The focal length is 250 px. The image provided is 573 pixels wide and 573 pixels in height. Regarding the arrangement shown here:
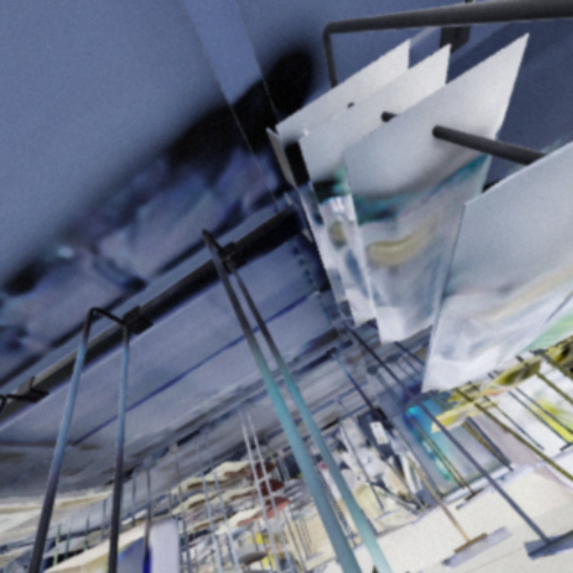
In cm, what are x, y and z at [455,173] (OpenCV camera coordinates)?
(9.0, -5.8, 14.8)

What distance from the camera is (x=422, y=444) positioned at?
91.3 centimetres

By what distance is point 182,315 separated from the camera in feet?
1.084

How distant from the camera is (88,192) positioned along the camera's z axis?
0.205 meters

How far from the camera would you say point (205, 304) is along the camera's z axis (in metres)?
0.335

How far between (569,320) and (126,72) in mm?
355

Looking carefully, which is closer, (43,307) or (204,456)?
(43,307)

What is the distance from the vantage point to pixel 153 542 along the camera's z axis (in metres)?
0.324

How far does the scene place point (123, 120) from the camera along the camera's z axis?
19.1 cm

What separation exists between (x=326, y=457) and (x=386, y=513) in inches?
36.16

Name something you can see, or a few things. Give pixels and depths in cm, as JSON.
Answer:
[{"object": "hanging package", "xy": [509, 282], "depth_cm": 10.7}]

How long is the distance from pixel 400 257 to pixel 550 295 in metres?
0.076

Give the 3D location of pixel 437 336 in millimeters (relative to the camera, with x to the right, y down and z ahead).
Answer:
(92, 34, 158)

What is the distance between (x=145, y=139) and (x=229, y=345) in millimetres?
308

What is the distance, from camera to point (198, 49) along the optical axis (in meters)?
0.188

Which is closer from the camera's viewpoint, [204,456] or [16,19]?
[16,19]

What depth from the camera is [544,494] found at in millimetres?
1011

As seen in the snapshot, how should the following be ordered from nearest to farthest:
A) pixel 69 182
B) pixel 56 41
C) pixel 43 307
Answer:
1. pixel 56 41
2. pixel 69 182
3. pixel 43 307
